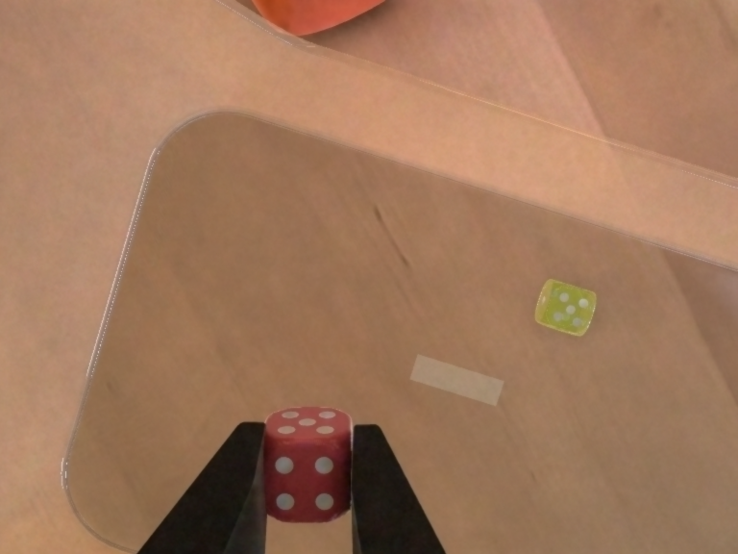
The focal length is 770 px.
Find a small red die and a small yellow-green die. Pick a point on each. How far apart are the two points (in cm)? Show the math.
Small red die: pixel (310, 484), depth ≈ 11.6 cm
Small yellow-green die: pixel (578, 303), depth ≈ 22.7 cm
Difference across the image ≈ 7.4 cm
Depth difference = 22.7 − 11.6 = 11.1 cm
Total distance = √(difference across the image² + depth difference²) = √(7.4² + 11.1²) = 13.3 cm
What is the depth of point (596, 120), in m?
0.240
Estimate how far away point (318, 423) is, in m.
0.120
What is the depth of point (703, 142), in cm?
24.0
